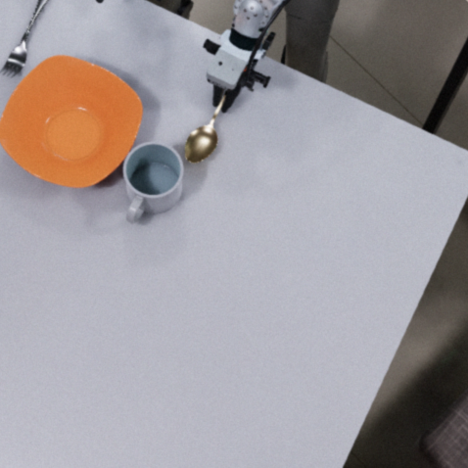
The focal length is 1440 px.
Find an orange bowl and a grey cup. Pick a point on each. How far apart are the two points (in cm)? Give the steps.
Orange bowl: at (80, 110), depth ≈ 218.9 cm
Grey cup: at (154, 179), depth ≈ 216.2 cm
Difference across the image ≈ 15.5 cm
Depth difference = 218.9 − 216.2 = 2.7 cm
Total distance = √(difference across the image² + depth difference²) = √(15.5² + 2.7²) = 15.7 cm
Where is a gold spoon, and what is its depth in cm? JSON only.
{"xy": [195, 147], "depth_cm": 217.3}
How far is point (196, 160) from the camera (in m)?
2.156
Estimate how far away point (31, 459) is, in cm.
200.7
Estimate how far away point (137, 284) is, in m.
2.107
